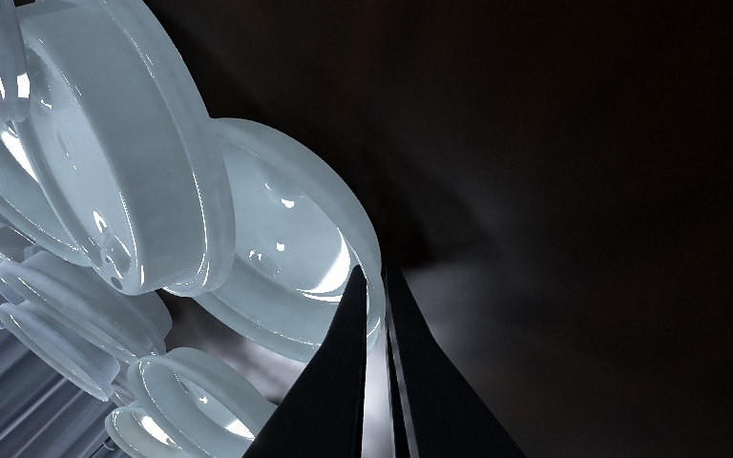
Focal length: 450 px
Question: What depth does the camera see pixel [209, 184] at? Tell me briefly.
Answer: 3.8 inches, roughly.

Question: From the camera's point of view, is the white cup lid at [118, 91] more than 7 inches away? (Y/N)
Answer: N

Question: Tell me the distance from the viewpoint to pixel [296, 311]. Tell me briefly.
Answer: Approximately 6.4 inches.

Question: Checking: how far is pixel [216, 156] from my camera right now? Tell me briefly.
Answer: Looks like 3.8 inches.

